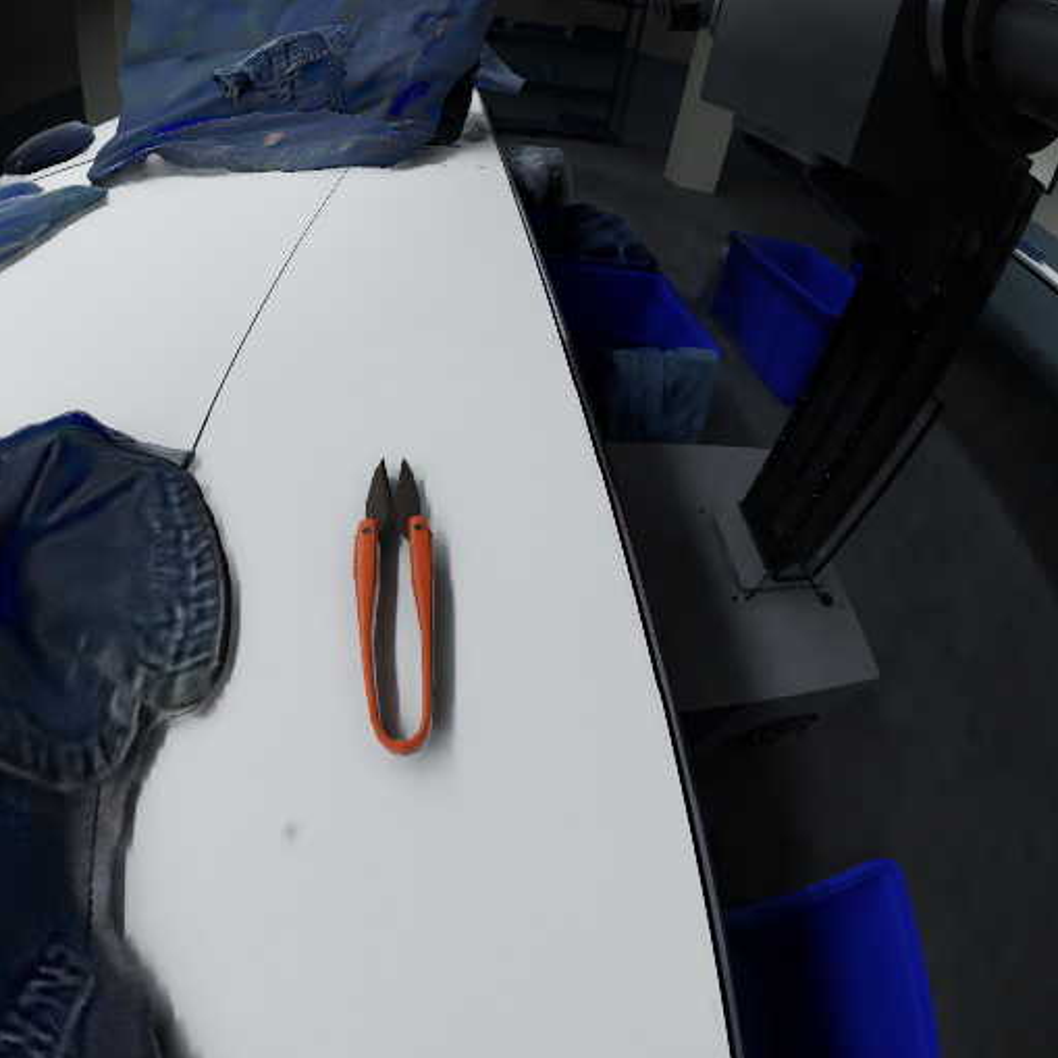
Compared to 1 cm, is the orange handled thread snips wider? Return a boolean.
Answer: true
distance the orange handled thread snips at [366, 572] and the denim garment at [3, 229]
Answer in a sentence.
Answer: The direct distance between the orange handled thread snips at [366, 572] and the denim garment at [3, 229] works out to 62.2 cm.
I'm trying to figure out if the orange handled thread snips or the denim garment at [3, 229] is closer to the camera. Which? Answer in a sentence.
Answer: Of the orange handled thread snips and the denim garment at [3, 229], the shallower in depth is the orange handled thread snips.
